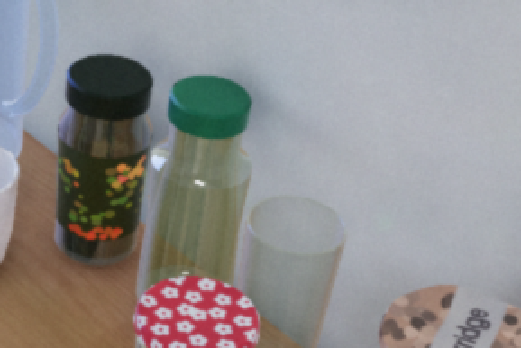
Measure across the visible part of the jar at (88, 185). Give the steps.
True size ≈ 6.7 cm
Edges: (56, 183), (144, 191)
Size in pixels = √((144 - 56)² + (191 - 183)²) = 88 px
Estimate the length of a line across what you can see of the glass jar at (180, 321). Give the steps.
True size ≈ 8.2 cm
Edges: (133, 321), (259, 321)
Size in pixels = 259 - 133 = 126 px
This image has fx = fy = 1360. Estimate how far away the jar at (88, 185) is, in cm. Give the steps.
Depth = focal length · true size / size in pixels = 1360 · 6.7 / 88 = 103.5 cm
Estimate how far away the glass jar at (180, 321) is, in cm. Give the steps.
Depth = focal length · true size / size in pixels = 1360 · 8.2 / 126 = 88.5 cm
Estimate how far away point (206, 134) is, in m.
0.913
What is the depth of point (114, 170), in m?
0.997
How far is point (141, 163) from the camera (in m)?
1.009
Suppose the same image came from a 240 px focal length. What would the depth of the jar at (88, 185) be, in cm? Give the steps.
Depth = focal length · true size / size in pixels = 240 · 6.7 / 88 = 18.3 cm
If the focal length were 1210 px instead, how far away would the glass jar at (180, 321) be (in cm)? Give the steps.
Depth = focal length · true size / size in pixels = 1210 · 8.2 / 126 = 78.7 cm
